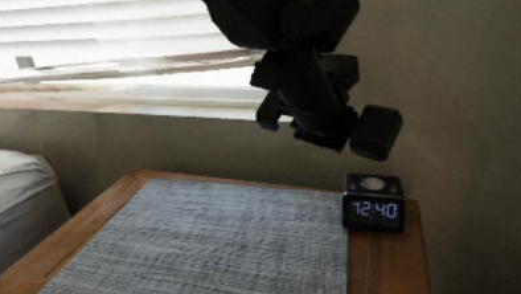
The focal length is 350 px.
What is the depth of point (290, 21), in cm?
30.2
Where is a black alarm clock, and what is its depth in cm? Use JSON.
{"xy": [365, 212], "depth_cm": 57.6}
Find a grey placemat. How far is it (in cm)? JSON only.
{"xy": [234, 274], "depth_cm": 52.2}
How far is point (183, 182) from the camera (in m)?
0.778
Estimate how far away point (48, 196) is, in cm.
89.2
